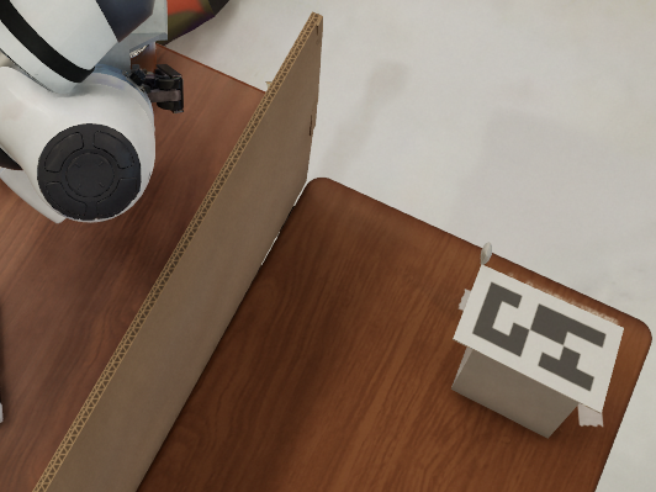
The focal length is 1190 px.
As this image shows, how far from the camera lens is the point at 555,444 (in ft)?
3.92

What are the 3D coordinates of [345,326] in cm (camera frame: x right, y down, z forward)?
(1.8, 8.3, 122.9)

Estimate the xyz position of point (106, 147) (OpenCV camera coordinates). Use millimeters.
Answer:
(-145, -65, 775)

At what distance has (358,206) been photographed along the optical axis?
1.29m

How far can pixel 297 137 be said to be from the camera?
45.14 inches

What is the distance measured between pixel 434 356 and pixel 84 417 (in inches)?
17.98

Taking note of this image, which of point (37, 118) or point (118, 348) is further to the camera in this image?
point (118, 348)

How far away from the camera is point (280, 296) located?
1.24 meters

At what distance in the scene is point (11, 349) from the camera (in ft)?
3.48

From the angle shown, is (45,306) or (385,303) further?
(385,303)

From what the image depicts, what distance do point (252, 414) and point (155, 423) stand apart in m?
0.12

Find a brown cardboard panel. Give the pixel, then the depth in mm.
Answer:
[82,485], 923 mm

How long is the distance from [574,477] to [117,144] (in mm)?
627

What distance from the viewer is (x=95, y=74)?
34.75 inches

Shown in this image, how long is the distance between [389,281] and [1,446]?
17.33 inches

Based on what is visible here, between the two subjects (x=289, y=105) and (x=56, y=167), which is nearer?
(x=56, y=167)

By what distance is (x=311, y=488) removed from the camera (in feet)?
3.78

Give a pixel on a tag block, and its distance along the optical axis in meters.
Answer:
[554,370], 1.102 meters

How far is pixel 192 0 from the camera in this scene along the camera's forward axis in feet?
6.84
